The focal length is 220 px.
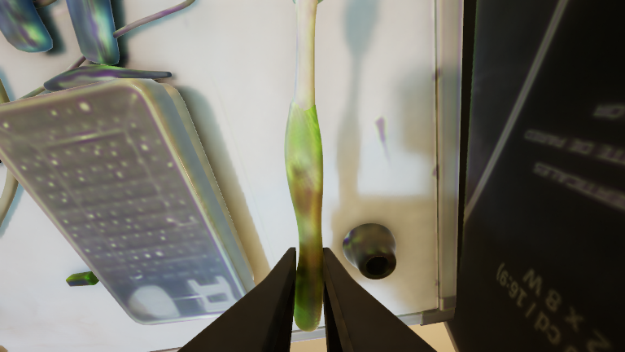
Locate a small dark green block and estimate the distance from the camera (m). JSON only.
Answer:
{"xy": [90, 280], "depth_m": 0.172}

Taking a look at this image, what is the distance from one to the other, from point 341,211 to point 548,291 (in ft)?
0.491

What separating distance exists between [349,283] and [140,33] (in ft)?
0.521

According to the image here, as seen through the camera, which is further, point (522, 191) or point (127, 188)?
point (522, 191)

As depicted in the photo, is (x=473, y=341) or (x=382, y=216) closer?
(x=382, y=216)

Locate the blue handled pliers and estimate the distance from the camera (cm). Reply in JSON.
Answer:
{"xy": [94, 50], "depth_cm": 11.2}

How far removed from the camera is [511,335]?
17.4 centimetres

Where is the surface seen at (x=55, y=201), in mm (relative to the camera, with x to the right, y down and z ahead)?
(-141, 14, 123)

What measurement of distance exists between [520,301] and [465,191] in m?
0.127

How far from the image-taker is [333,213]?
6.34 inches

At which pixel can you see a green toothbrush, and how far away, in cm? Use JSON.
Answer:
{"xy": [309, 220], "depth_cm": 9.2}

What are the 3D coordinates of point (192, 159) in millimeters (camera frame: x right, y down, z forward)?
(-65, -9, 121)

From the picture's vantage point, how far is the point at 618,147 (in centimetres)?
12.9

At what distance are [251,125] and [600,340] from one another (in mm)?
228

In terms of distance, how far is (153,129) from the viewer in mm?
106

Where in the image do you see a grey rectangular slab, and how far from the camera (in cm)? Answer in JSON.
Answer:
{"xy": [148, 205], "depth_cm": 12.3}

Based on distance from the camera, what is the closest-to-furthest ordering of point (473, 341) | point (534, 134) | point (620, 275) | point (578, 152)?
point (620, 275)
point (578, 152)
point (534, 134)
point (473, 341)

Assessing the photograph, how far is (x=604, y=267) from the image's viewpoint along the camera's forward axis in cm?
12.5

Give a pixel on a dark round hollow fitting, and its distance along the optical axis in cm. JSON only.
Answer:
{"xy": [360, 249], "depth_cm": 15.3}

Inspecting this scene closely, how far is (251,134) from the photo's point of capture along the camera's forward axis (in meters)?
0.140

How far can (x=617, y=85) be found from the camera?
0.442 ft

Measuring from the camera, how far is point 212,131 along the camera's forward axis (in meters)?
0.139
